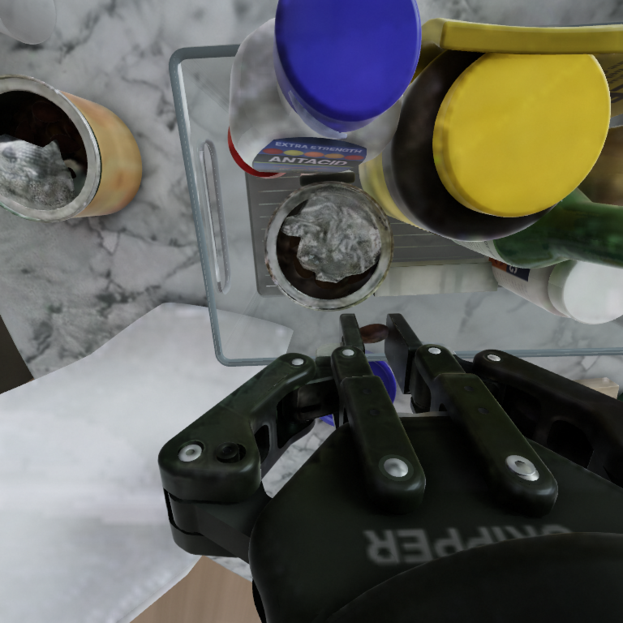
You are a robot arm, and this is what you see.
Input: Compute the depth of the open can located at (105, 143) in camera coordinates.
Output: about 234mm
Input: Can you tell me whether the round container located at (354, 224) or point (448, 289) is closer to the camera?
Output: the round container located at (354, 224)
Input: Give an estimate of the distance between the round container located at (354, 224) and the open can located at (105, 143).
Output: about 175mm
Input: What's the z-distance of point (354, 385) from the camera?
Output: about 98mm
